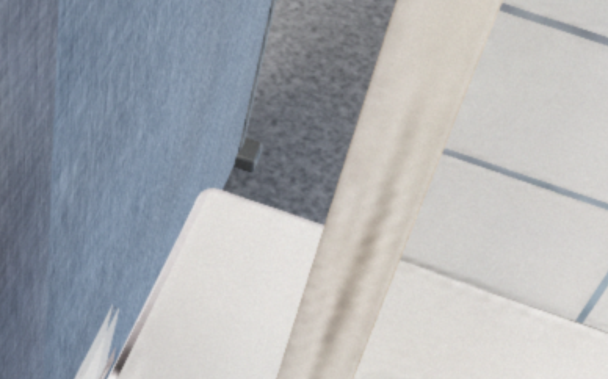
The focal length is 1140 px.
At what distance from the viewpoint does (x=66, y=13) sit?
40.0cm

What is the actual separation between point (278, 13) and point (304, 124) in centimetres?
17.3

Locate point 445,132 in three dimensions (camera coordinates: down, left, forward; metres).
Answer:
(-0.006, -0.015, 0.126)

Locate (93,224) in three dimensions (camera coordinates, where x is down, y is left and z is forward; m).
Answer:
(0.018, 0.105, 0.564)

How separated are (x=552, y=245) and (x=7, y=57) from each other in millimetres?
190

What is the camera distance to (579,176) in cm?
22.5

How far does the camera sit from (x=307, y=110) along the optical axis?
120.4 cm

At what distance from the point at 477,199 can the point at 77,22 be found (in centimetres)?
22.6

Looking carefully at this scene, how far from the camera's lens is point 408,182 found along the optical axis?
0.438ft

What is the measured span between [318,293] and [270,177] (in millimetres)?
978

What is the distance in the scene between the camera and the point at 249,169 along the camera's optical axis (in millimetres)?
1126

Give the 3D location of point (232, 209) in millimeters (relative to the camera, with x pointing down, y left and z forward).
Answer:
(4, 16, 257)

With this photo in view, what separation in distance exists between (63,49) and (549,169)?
234mm

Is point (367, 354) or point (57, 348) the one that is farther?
point (57, 348)

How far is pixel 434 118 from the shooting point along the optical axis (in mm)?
126

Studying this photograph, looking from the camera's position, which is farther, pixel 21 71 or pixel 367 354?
pixel 21 71

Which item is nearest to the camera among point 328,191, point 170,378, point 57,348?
point 170,378

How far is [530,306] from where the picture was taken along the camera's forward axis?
25.5 centimetres

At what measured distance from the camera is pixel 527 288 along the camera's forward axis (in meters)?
0.25

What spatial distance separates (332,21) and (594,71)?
1.11m

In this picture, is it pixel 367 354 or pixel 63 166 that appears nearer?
pixel 367 354

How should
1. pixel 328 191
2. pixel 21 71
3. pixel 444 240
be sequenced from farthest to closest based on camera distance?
pixel 328 191, pixel 21 71, pixel 444 240

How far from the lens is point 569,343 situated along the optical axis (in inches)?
9.86
